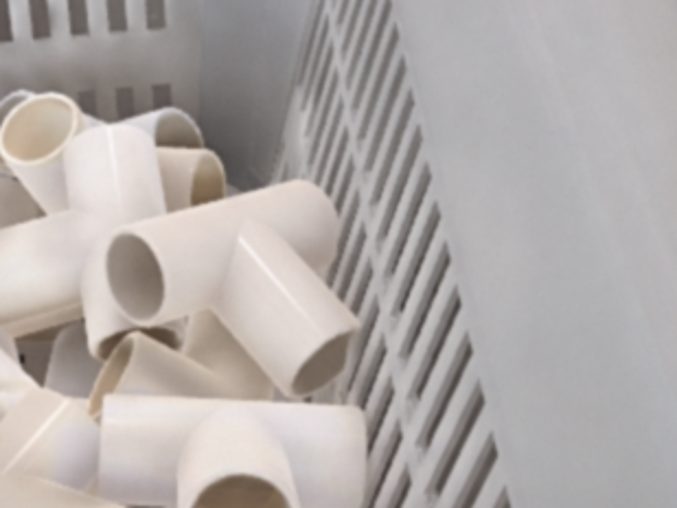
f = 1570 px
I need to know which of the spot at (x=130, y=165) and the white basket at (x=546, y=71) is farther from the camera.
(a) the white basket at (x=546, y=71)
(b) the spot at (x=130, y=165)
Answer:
b
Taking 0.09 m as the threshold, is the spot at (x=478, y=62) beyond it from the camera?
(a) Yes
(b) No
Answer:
a
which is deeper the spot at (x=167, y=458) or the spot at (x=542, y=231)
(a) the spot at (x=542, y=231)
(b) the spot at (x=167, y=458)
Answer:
b
